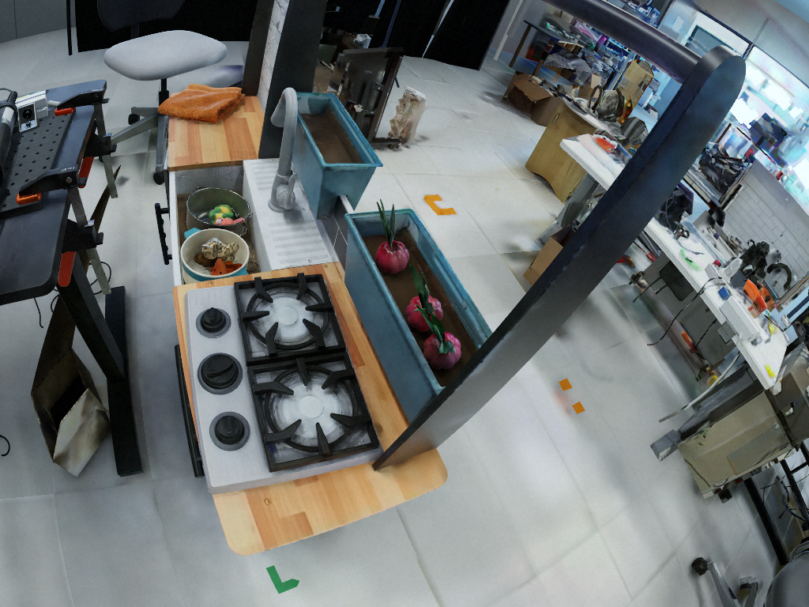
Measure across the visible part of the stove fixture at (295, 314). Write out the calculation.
Physical span: about 13.6 cm
Endpoints: (238, 324), (333, 309)
Span in pixels = sqrt((333 - 238)^2 + (324 - 309)^2) = 96 px
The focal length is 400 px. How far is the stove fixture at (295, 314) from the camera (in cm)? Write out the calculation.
Depth = focal length * physical span / span in pixels = 400 * 13.6 / 96 = 56.7 cm
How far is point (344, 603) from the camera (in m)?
0.785
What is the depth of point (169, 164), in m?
0.708
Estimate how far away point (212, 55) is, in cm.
130.2
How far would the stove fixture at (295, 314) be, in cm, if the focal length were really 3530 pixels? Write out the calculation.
Depth = focal length * physical span / span in pixels = 3530 * 13.6 / 96 = 500.1 cm
